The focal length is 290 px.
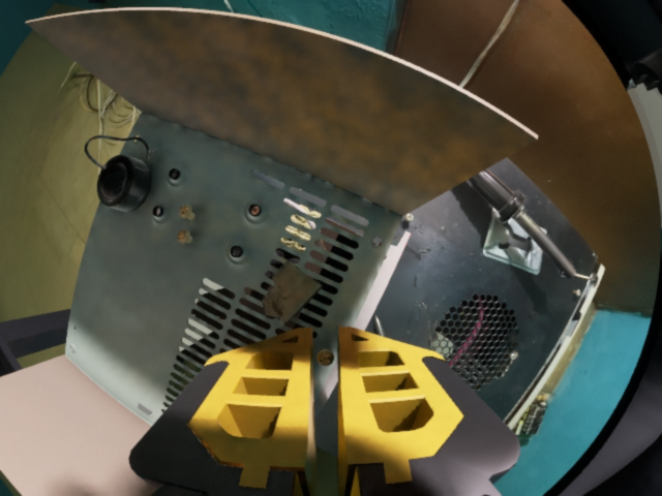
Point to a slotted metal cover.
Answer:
[124,306]

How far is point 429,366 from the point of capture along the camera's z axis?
0.060m

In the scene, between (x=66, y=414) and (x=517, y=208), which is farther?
(x=517, y=208)

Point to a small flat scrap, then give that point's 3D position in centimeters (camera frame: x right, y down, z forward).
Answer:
(289,299), at (-1.6, 2.0, 11.2)

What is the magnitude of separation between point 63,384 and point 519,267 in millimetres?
315

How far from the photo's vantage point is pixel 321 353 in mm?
95

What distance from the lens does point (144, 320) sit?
0.376 ft

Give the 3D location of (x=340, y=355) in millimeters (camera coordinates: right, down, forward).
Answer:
(2, 27, 68)

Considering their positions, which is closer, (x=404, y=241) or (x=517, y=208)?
(x=404, y=241)

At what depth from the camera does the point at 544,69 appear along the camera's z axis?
0.782ft

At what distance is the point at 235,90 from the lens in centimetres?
6.0

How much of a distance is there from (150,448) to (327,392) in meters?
0.093

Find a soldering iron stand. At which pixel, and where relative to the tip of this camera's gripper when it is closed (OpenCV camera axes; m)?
(491,248), offset (0.123, -0.029, 0.103)

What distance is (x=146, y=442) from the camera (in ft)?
0.103

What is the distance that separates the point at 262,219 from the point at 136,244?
0.212 feet

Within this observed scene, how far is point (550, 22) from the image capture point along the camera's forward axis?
0.580ft

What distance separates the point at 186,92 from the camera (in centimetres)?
7.1

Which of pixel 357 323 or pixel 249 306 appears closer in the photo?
pixel 357 323

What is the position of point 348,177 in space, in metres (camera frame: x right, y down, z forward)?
(0.006, -0.024, 0.096)

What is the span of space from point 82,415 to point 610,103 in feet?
1.721
